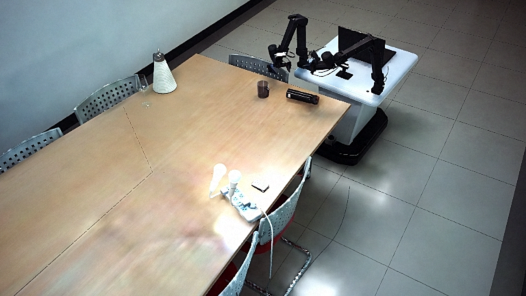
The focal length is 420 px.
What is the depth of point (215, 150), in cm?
247.8
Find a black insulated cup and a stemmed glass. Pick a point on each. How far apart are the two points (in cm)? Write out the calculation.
Black insulated cup: pixel (303, 95), depth ~ 278.4 cm
Stemmed glass: pixel (140, 81), depth ~ 265.8 cm
Difference in the image plane ~ 104.0 cm
Depth difference = 278.4 - 265.8 = 12.6 cm
Total distance = sqrt(difference in the image plane**2 + depth difference**2) = sqrt(104.0**2 + 12.6**2) = 104.8 cm
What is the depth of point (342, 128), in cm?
339.5
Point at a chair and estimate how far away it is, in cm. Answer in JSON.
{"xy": [278, 214], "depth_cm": 210.5}
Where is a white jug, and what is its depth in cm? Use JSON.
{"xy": [161, 66], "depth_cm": 281.5}
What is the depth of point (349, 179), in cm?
331.6
